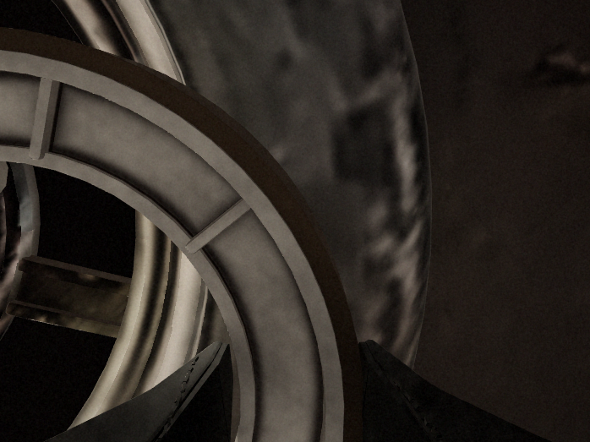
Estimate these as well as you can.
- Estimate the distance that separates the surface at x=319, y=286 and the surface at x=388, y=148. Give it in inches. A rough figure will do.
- Estimated: 3 in.
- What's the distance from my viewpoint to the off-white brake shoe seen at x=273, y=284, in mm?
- The off-white brake shoe seen at x=273, y=284 sits about 126 mm away.
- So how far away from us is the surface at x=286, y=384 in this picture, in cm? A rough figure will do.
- Approximately 13 cm.
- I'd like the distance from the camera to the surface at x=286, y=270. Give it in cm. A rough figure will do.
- 13 cm or so.
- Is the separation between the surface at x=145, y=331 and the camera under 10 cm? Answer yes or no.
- no
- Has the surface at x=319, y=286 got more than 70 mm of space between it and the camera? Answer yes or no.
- yes
